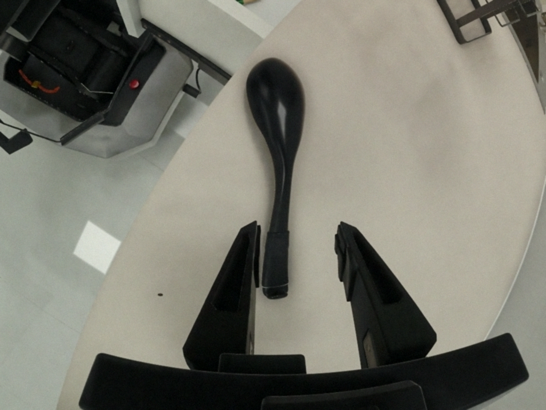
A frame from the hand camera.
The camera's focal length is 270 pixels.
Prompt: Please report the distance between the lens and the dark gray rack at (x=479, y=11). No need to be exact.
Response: about 7 in

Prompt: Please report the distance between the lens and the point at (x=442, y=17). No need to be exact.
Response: about 8 in

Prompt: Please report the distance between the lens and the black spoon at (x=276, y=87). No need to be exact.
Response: about 6 in

